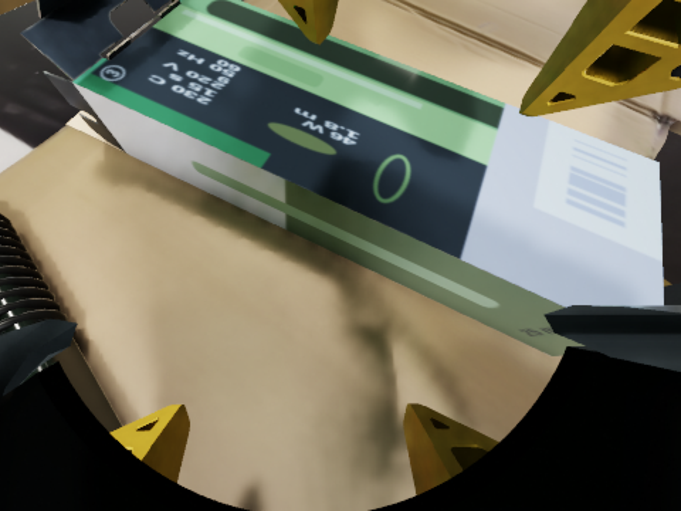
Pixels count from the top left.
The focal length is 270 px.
distance from camera to point x=475, y=310 - 187 mm
camera depth of point x=10, y=232 - 145 mm
point x=406, y=213 to point x=380, y=446 dist - 133 mm
sensor-to-point x=673, y=2 distance - 81 mm
